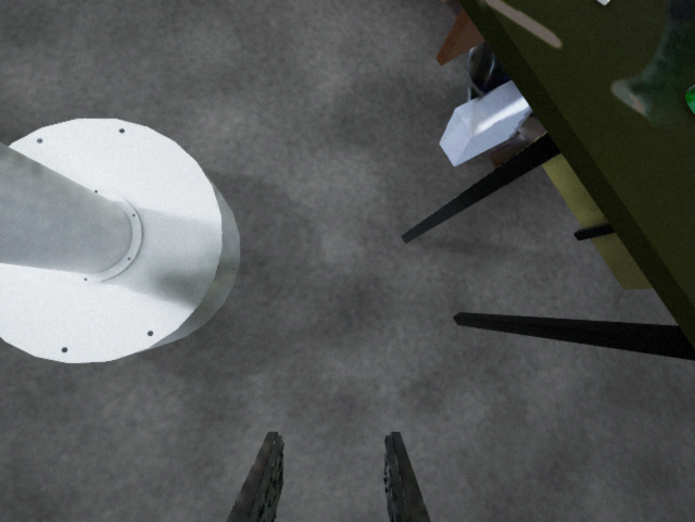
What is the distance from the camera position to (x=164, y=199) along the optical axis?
2.519 feet

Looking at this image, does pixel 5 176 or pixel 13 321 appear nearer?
pixel 5 176

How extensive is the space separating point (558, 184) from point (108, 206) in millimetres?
1230

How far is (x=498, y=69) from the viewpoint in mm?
1073

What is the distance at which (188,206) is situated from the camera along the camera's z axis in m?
0.772

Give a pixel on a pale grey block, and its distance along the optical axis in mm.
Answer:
(495,110), 1007 mm

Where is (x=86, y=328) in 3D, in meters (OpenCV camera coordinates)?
(-0.520, 0.135, 0.722)

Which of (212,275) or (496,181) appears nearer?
(496,181)

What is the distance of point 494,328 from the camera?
870 millimetres

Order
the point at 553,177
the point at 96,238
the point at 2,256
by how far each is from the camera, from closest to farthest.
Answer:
the point at 2,256, the point at 96,238, the point at 553,177

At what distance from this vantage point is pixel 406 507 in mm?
111

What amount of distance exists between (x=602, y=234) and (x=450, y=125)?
1.806 feet

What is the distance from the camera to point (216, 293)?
2.763 ft

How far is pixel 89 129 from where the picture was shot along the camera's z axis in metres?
0.766

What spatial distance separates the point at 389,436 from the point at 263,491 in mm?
54

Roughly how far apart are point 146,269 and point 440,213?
0.630 meters

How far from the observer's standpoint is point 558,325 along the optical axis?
2.098 ft

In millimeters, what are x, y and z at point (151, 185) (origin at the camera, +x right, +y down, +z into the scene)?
(-415, -160, 768)
